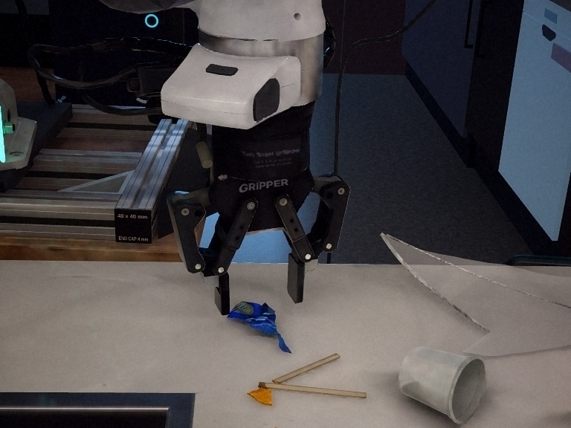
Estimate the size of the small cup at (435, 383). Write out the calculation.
Actual size ≈ 6.2 cm
Endpoints: (398, 377), (484, 392)
Apparent size = sqrt((484 - 398)^2 + (392 - 377)^2) = 87 px
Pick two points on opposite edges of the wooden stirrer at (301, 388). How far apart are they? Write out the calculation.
Actual size ≈ 7.8 cm
Endpoints: (258, 384), (366, 395)
Apparent size = sqrt((366 - 258)^2 + (395 - 384)^2) = 109 px
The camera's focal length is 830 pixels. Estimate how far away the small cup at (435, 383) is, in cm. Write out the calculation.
Depth = focal length * actual size / apparent size = 830 * 6.2 / 87 = 59.1 cm
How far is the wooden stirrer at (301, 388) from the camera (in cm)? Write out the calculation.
Depth = focal length * actual size / apparent size = 830 * 7.8 / 109 = 59.4 cm
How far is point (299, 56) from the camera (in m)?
0.55
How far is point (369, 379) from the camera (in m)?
0.62
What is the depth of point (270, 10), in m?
0.53
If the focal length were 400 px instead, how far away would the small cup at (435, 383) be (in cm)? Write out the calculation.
Depth = focal length * actual size / apparent size = 400 * 6.2 / 87 = 28.5 cm
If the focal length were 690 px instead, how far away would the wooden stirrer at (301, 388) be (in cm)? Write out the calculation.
Depth = focal length * actual size / apparent size = 690 * 7.8 / 109 = 49.4 cm
